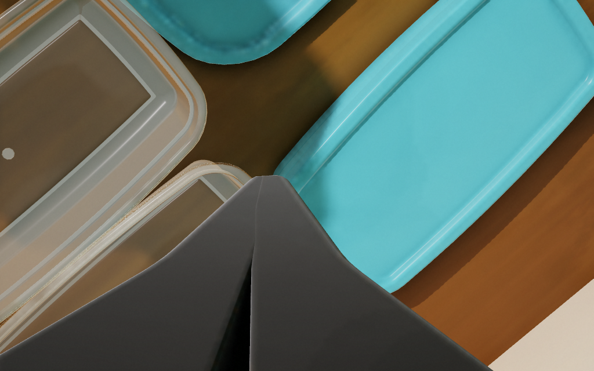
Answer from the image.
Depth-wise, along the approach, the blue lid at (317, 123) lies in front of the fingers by 18.3 centimetres.
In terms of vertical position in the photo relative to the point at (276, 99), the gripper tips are further down.
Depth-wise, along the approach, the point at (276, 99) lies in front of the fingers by 18.3 centimetres.
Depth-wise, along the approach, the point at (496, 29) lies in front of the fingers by 19.5 centimetres.
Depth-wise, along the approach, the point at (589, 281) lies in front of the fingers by 19.5 centimetres.
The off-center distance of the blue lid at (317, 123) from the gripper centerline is 1.2 centimetres to the right.
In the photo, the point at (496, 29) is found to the right of the gripper.
